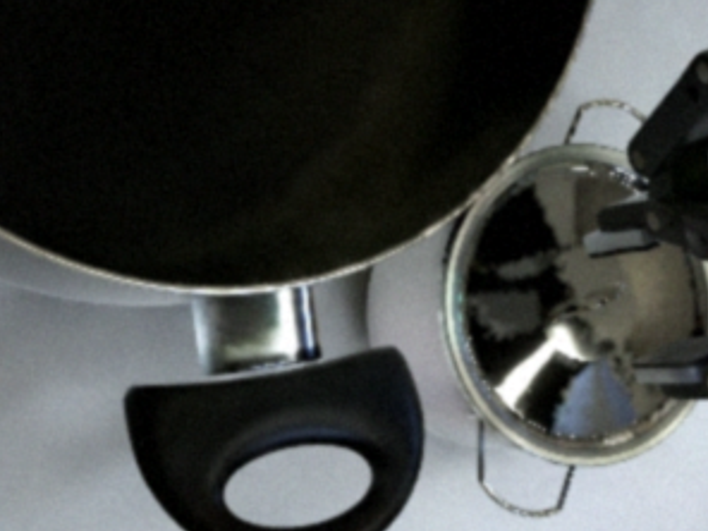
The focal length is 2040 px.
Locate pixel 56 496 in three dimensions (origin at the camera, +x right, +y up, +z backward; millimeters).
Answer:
(-90, -70, -618)

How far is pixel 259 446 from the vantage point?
0.53 meters

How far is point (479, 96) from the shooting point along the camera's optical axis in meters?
0.62

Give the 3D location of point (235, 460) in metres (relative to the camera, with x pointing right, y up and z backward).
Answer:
(-0.031, -0.051, -0.529)

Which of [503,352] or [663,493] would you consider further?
[663,493]

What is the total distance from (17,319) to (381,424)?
132 mm

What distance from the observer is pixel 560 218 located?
0.62 meters

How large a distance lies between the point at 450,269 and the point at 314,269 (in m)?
0.05

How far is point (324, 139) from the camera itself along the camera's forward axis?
0.66m

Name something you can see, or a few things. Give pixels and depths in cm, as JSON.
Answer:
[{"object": "tall small steel pot", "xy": [410, 295], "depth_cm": 63.4}]

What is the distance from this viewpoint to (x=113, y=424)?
62.7cm

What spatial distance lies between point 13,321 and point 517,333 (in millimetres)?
152

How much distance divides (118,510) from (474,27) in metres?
0.19

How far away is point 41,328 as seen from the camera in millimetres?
620

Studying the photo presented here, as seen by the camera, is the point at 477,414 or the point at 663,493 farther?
the point at 663,493

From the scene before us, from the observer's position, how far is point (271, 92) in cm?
65.2

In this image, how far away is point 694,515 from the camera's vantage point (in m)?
0.71
